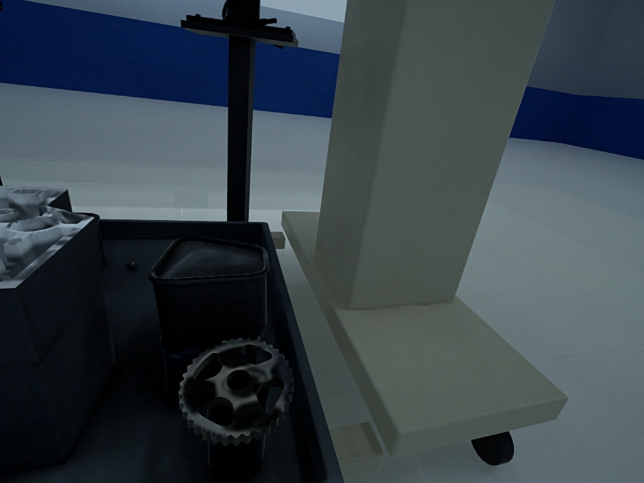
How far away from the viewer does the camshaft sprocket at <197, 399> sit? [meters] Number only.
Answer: 0.265
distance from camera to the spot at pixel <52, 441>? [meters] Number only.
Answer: 0.292
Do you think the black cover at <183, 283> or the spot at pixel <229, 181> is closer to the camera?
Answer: black cover at <183, 283>
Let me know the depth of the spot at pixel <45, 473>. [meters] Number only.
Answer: 0.297
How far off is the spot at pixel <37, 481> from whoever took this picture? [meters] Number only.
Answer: 0.291
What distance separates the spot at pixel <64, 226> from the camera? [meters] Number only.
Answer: 0.324
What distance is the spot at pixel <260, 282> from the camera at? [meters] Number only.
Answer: 0.352
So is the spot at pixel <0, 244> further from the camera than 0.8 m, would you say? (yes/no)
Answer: No
